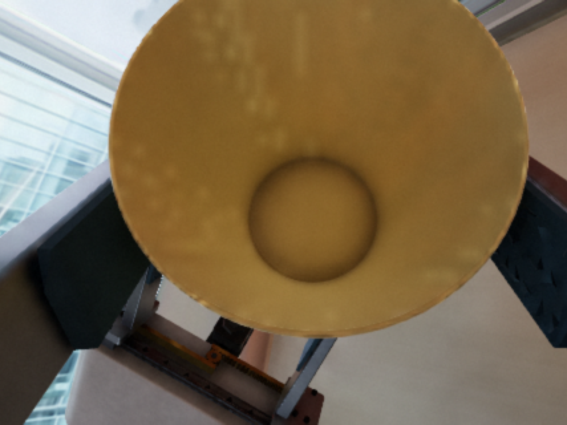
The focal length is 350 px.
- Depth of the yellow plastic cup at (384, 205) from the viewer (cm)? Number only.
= 13.0
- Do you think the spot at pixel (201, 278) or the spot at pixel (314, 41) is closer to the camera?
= spot at pixel (201, 278)
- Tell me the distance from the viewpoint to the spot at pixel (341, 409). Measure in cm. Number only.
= 52.2
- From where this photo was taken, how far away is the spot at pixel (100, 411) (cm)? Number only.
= 23.7
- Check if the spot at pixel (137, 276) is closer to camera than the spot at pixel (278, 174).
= Yes
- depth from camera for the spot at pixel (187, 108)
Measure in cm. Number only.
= 8.8
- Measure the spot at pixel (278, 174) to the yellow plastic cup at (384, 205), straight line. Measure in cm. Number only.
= 4.5
